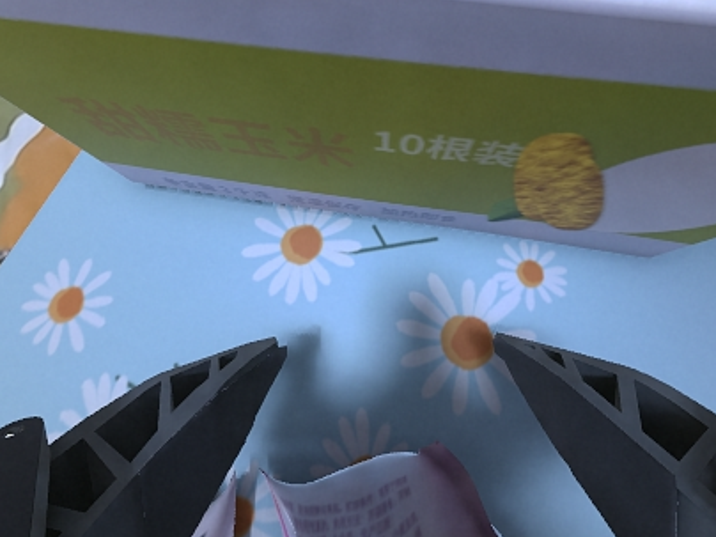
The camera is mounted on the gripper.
[request] If I'm looking through this camera, how far away is the point at (475, 11)? Answer in a sentence.
[reply] The image puts the point at (475, 11) at a depth of 2.2 in.
[request] Please verify whether the lens is less than 1 in from the point at (162, 404). Yes or no?
[reply] no
[request] How much is the distance from the point at (70, 147) to the point at (644, 78)? Answer in a sentence.
[reply] The estimated distance from the point at (644, 78) to the point at (70, 147) is 21.3 in.
[request] Tell me the distance between the camera and the point at (484, 78). Answer in a sentence.
[reply] Relative to the camera, the point at (484, 78) sits at a depth of 2.8 in.
